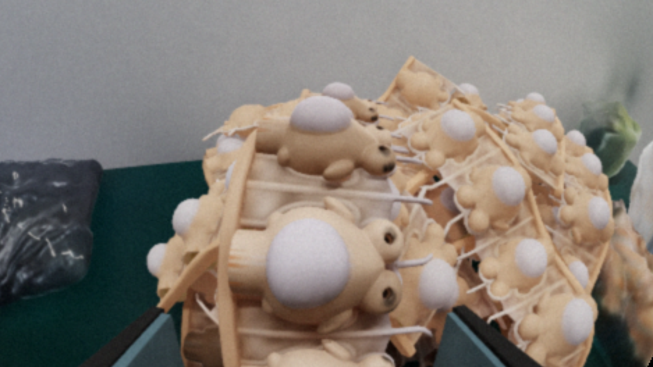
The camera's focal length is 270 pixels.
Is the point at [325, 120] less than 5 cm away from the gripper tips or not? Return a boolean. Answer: False
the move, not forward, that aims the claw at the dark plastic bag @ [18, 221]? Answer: Left by 24.9 cm, up by 0.9 cm
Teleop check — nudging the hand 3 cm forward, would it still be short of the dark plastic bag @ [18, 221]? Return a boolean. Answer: True
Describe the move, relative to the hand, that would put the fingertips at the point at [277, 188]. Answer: Left by 0.9 cm, up by 4.9 cm, forward by 1.5 cm
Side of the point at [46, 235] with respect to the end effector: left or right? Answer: Left
